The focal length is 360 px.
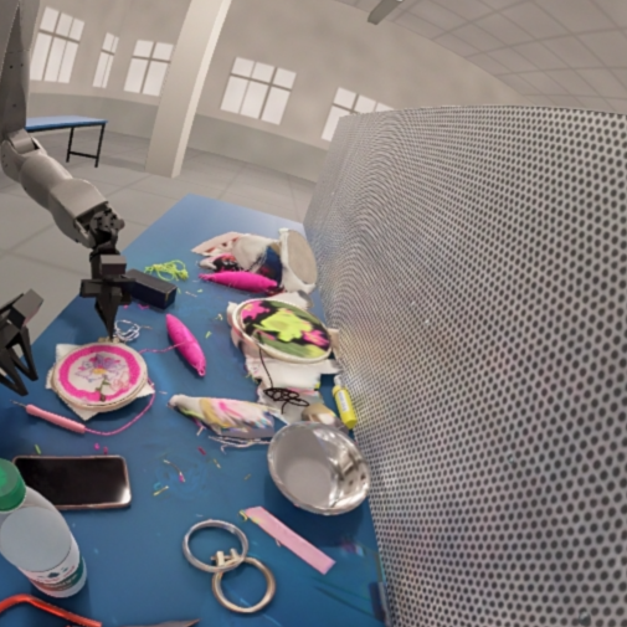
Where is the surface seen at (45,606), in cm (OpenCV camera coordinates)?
(-26.3, 30.7, 20.1)

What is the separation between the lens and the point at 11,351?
0.369m

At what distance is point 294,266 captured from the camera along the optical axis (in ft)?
3.481

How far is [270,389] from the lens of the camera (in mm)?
627

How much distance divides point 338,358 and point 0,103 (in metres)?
1.043

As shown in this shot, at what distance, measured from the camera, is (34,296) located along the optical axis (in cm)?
32.3

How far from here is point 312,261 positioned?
1175 mm

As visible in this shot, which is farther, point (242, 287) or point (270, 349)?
point (242, 287)

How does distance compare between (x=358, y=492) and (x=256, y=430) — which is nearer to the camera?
(x=358, y=492)

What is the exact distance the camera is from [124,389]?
1.608ft

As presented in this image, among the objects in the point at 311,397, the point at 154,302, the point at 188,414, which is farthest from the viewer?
the point at 154,302

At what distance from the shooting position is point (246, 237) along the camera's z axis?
101.7cm

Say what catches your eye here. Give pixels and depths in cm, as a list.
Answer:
- steel bowl (318, 482): 51.3 cm
- water bottle (65, 571): 19.7 cm
- embroidery hoop (273, 318): 78.8 cm

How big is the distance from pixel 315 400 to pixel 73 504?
449 millimetres

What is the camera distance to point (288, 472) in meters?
0.511

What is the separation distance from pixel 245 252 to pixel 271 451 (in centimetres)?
64.1

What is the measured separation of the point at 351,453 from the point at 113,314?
46.1 centimetres

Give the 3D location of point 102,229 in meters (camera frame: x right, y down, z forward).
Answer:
(-0.388, -0.156, 0.567)
